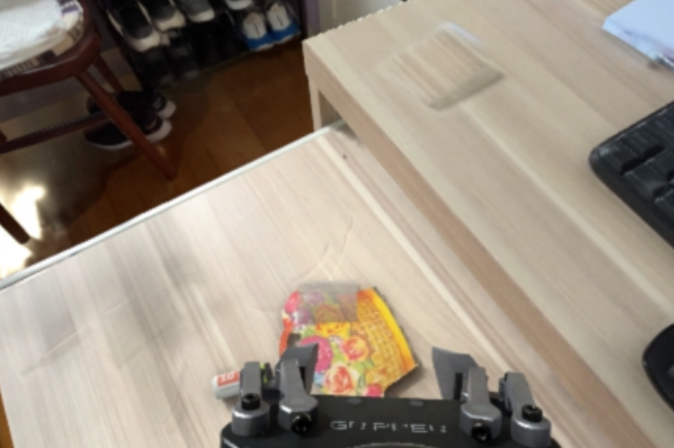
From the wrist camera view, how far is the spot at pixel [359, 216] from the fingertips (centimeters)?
15.6 cm
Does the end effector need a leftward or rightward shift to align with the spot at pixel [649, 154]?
Right
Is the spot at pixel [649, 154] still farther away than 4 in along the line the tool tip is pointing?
No
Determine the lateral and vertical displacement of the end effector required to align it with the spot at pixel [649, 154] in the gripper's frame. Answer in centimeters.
Right: 18.0 cm / up: 11.2 cm
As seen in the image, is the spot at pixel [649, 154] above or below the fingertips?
Above
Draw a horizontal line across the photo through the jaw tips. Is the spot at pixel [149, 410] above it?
No
